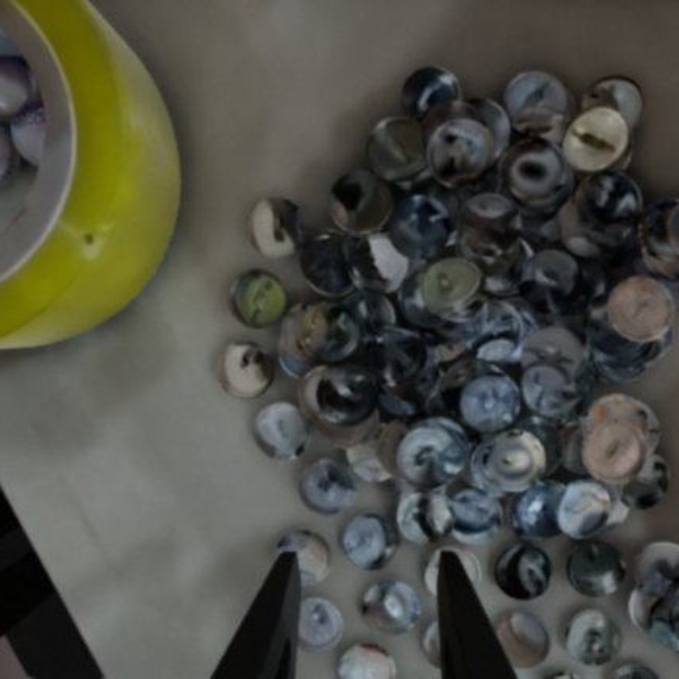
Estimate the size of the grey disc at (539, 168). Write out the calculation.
Physical size ≈ 2.0 cm
Opposite edges: (501, 168), (568, 168)
Size in pixels = 568 - 501 = 67 px
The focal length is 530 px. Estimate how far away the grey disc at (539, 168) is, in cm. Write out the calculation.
Distance from the camera = focal length * physical size / size in pixels = 530 * 2.0 / 67 = 15.8 cm
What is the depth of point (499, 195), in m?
0.168
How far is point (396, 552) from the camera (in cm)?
18.6
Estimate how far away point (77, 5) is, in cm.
14.0
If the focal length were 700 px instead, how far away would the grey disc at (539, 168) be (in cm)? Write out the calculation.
Distance from the camera = focal length * physical size / size in pixels = 700 * 2.0 / 67 = 20.9 cm
